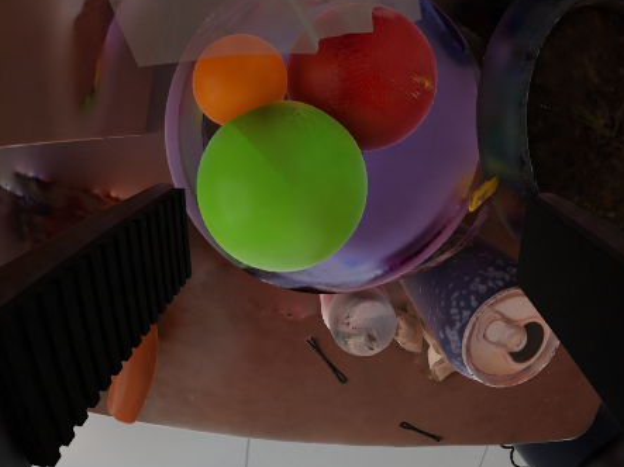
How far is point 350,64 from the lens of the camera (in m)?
0.17

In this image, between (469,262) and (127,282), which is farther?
(469,262)

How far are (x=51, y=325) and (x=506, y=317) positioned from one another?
0.21m

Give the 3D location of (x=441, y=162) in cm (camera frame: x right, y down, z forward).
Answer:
(6.9, -3.8, 24.5)

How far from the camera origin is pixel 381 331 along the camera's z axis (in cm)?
28.1

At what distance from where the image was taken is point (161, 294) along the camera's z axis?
86 millimetres

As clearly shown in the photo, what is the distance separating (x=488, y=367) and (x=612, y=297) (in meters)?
0.18

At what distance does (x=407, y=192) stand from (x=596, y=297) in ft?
0.67

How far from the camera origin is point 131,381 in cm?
31.6

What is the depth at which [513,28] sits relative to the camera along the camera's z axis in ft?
0.64

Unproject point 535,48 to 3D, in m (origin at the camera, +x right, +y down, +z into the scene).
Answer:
(0.104, -0.087, 0.191)

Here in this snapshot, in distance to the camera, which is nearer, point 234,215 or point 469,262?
point 234,215

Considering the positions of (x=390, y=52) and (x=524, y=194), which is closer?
(x=390, y=52)

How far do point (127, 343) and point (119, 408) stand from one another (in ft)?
0.99

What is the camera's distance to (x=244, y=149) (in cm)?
16.4

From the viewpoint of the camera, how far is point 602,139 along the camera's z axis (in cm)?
22.8

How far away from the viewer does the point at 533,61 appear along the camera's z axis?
7.57 inches
